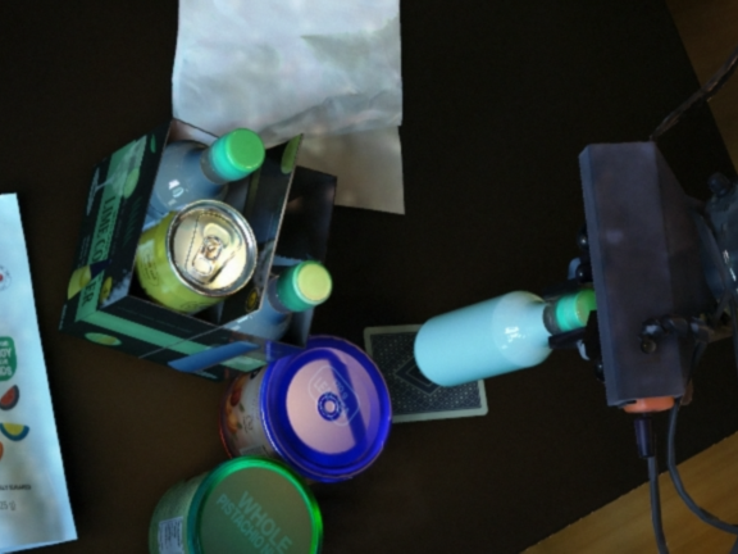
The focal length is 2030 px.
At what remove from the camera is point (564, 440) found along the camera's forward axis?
1.384 m

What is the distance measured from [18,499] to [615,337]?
1.182 ft

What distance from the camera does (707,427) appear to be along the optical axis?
145.1 centimetres

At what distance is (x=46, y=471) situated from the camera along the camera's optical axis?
1174 mm

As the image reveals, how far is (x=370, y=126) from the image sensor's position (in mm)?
1352

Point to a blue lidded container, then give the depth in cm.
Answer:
[309, 408], 121.4 cm

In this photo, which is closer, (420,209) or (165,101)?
(165,101)

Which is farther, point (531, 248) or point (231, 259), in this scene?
point (531, 248)

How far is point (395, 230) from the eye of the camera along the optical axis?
1348mm

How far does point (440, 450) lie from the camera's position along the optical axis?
1.331 m

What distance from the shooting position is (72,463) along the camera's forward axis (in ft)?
3.930

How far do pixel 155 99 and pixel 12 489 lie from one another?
0.894ft

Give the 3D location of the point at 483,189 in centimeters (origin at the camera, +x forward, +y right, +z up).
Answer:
(139.2, 7.9, 6.0)

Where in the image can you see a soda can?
(206, 260)

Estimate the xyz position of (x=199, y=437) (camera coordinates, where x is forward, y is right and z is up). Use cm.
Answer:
(124.3, -10.4, -9.8)

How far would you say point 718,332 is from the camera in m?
1.091

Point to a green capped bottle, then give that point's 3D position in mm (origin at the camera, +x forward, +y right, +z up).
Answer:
(451, 354), at (1287, 52, -49)

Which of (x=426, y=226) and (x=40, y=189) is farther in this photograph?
(x=426, y=226)

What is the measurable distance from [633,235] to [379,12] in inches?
15.76

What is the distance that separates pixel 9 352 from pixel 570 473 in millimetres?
408
